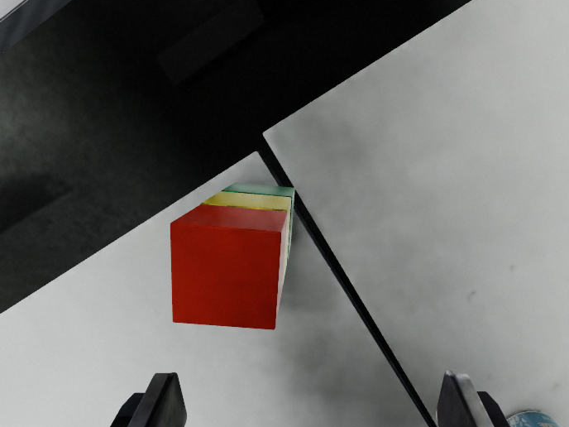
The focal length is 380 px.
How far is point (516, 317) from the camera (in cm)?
35.2
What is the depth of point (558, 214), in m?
0.322
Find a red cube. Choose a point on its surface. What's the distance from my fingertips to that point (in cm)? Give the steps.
Where the fingertips would meet: pixel (311, 365), depth ≈ 13.7 cm
Red cube: pixel (224, 242), depth ≈ 17.0 cm
Forward = object depth − fingertip depth = 17.0 − 13.7 = 3.3 cm
Right of the fingertips ≈ -4.0 cm
Down from the fingertips ≈ -4.6 cm
Straight-line distance = √(forward² + right² + down²) = √(3.3² + (-4.0)² + (-4.6)²) = 6.9 cm
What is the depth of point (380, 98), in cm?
29.2
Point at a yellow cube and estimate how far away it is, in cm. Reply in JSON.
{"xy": [259, 201], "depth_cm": 23.5}
